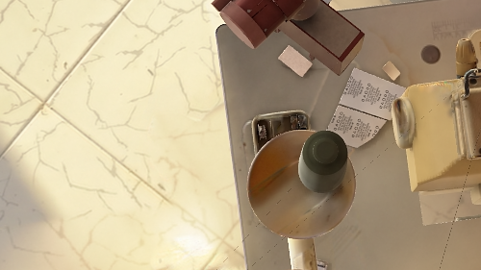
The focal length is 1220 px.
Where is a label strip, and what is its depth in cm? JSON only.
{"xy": [378, 94], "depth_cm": 165.6}
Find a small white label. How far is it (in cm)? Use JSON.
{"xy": [297, 62], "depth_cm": 165.6}
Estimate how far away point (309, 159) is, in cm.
125.7
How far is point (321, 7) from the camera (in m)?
1.42
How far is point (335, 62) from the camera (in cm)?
143.6
